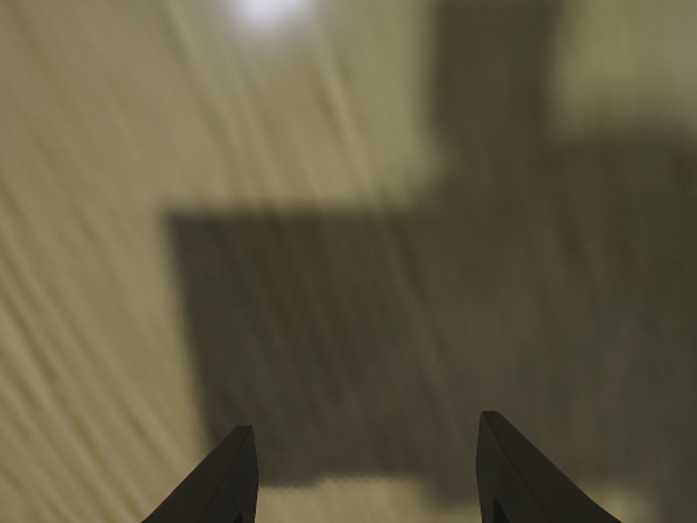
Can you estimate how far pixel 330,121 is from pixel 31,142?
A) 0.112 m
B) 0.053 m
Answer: B
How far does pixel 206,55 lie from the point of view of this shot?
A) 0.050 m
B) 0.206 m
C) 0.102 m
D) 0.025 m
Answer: C
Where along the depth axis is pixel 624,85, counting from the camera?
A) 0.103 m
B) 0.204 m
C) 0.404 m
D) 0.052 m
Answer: A
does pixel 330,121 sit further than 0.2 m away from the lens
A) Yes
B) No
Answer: B
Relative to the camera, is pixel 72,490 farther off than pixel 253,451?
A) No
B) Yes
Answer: B
